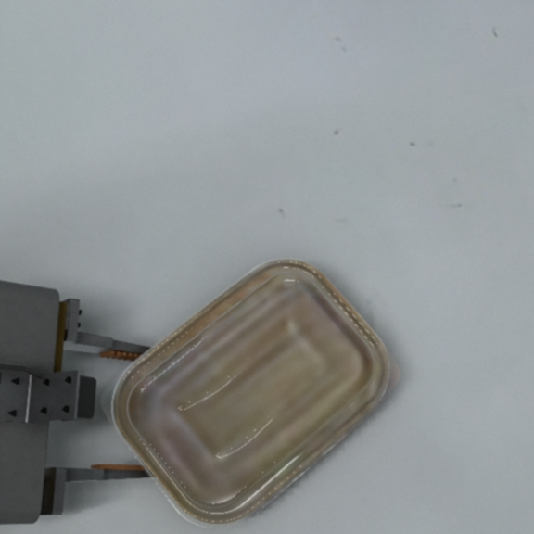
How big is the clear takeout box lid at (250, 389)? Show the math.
Physical size ≈ 16.8 cm
Endpoints: (148, 475), (352, 305)
Apparent size = √((352 - 148)² + (475 - 305)²) = 266 px
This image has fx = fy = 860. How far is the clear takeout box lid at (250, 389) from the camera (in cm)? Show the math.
Distance = focal length · physical size / apparent size = 860 · 16.8 / 266 = 54.3 cm
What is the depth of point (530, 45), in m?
0.684
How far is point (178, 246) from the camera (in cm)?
61.1
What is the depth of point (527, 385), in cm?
60.8
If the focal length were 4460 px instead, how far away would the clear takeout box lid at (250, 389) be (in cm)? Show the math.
Distance = focal length · physical size / apparent size = 4460 · 16.8 / 266 = 281.7 cm
